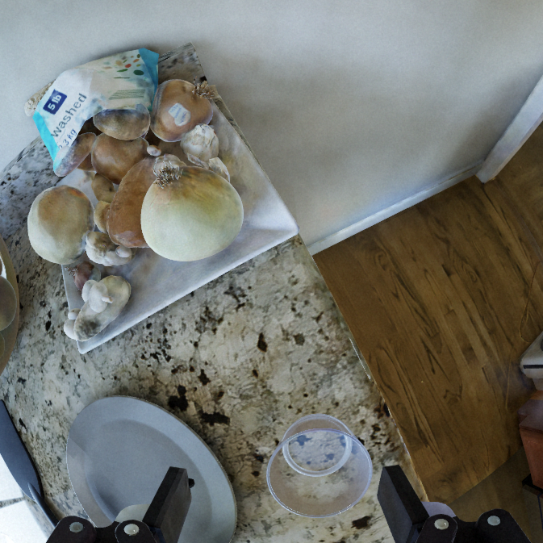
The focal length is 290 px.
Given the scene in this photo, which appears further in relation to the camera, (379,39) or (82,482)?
(379,39)

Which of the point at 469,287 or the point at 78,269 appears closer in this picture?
the point at 78,269

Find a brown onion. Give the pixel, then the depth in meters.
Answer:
[187, 101], 0.274 meters

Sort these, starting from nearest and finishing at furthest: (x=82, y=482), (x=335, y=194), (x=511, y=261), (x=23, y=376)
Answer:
1. (x=82, y=482)
2. (x=23, y=376)
3. (x=335, y=194)
4. (x=511, y=261)

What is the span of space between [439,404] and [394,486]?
3.994 ft

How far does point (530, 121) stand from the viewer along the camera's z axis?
29.11 inches

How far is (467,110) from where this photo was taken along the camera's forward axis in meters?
0.677

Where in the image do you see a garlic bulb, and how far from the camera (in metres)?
(108, 256), 0.265 metres

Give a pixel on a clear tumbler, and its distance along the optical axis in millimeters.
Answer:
(306, 467), 222 millimeters

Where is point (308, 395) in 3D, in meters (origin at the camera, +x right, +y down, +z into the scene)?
(0.034, 0.115, 0.246)

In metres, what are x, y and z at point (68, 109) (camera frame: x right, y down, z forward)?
(-0.226, -0.179, 0.225)

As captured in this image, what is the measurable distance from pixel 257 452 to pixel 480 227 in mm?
1483

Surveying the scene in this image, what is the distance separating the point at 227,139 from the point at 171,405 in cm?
30.3

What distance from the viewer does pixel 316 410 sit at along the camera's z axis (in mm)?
241

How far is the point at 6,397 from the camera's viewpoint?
0.922 ft

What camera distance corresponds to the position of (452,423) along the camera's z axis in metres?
0.943

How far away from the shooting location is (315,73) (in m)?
0.414

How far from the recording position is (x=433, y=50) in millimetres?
416

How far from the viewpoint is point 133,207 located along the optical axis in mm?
258

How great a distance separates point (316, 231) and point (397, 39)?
760 mm
